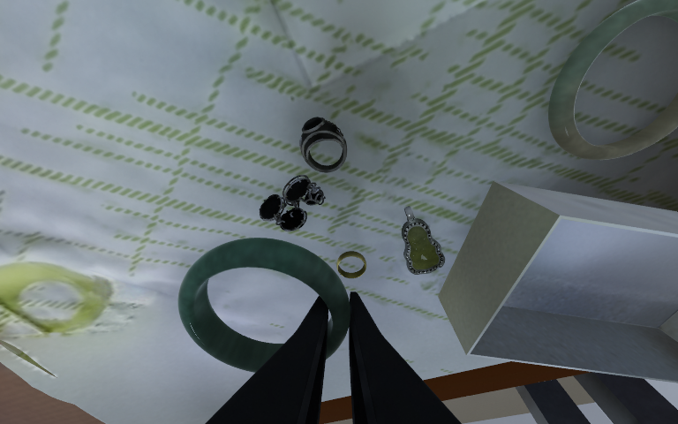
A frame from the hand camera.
I'm the arm. In my wrist camera, how far is the pale jade bangle at (631, 12) above or below where I'm pointing (inches)?
4.7 inches up.
The pale jade bangle at (631, 12), left of the hand or right of it?
Right.
fingers to the thin gold ring at (350, 276) how far
I need it in inches.
Around 2.5 inches.
Determine whether the silver ring at (312, 135) is within 2 inches of the end-effector fingertips.
No.
Side offset from my fingertips to the black stone jewelry at (268, 206) (inches)?
1.7 inches to the left.
Quick sanity check: is the white cardboard box at (529, 276) closer than 13 inches to the end effector tips?
Yes.
